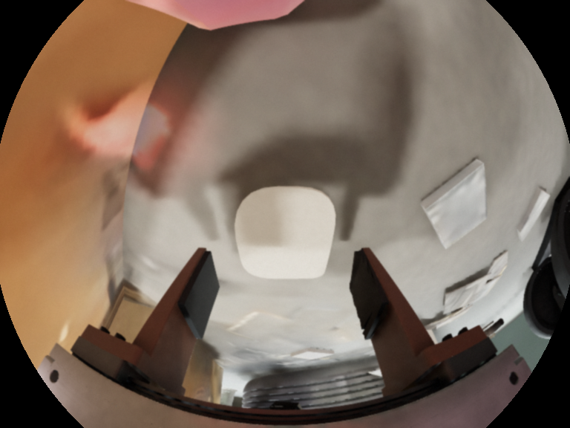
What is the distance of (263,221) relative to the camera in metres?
0.106

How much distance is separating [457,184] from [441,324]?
0.832 ft

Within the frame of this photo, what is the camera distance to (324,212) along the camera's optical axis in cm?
10.3

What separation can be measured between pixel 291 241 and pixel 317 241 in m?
0.015

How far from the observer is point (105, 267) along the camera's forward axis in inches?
4.00

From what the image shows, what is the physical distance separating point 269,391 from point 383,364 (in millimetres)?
413

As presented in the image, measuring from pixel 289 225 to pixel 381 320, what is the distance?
0.065 metres

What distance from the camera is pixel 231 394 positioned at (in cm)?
85.2

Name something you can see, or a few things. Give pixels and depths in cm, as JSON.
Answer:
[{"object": "flat grey slab", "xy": [464, 189], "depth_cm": 9.0}]

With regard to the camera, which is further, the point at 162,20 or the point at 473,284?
the point at 473,284

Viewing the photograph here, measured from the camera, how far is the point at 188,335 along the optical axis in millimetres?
65

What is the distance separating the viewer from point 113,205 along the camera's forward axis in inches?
3.54

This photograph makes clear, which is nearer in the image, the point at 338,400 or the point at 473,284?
the point at 473,284

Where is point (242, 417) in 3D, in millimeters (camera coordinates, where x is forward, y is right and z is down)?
(29, -10, 47)

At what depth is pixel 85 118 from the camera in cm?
3.8

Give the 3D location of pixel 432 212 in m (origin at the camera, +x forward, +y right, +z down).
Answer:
(0.100, 0.089, -0.001)

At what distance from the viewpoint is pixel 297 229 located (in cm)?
10.9

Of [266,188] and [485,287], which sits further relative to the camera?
[485,287]
